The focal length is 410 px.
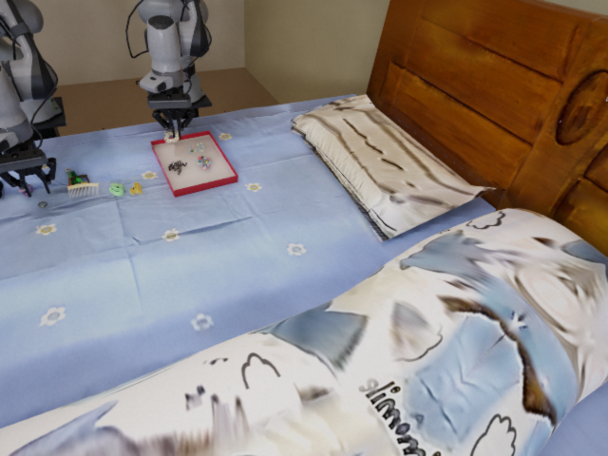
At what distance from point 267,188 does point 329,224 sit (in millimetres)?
254

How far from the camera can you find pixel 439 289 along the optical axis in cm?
84.1

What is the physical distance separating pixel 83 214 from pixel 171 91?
43.8 cm

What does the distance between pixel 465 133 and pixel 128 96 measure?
7.901ft

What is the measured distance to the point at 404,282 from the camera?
86.5 centimetres

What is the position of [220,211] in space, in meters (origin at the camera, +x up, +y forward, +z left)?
(0.050, 1.231, 0.249)

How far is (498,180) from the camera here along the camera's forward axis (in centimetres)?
131.6

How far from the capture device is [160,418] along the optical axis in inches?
23.51

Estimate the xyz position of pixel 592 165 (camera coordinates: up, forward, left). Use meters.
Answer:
(0.161, 1.064, -0.747)

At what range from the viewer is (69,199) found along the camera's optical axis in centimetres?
122.1

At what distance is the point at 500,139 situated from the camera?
1285 millimetres

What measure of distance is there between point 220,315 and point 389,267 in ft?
1.325

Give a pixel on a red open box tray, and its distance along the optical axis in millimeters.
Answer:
(170,152), 1430 millimeters

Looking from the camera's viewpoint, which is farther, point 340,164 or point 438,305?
point 340,164

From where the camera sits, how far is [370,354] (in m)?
0.721

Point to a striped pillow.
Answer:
(367, 159)

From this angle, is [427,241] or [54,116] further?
[54,116]

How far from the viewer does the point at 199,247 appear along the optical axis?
3.677ft

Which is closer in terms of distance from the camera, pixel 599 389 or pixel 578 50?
pixel 599 389
